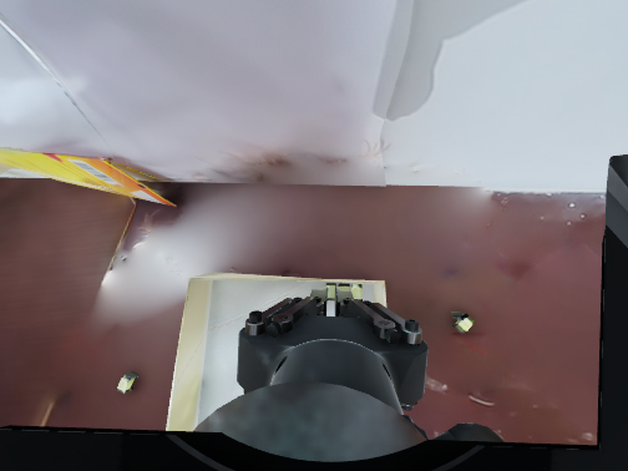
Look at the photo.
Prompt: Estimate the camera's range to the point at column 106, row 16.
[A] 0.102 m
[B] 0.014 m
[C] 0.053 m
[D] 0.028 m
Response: [A] 0.102 m

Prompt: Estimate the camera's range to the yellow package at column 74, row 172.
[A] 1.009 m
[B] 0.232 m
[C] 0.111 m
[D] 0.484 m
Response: [B] 0.232 m

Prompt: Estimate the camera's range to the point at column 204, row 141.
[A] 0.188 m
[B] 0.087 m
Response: [A] 0.188 m

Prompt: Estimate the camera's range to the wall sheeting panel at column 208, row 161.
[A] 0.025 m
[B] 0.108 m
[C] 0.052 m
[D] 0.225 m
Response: [D] 0.225 m

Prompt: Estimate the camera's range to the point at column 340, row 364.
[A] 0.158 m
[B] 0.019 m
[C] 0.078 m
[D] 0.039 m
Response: [C] 0.078 m

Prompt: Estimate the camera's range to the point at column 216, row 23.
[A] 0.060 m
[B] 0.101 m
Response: [B] 0.101 m

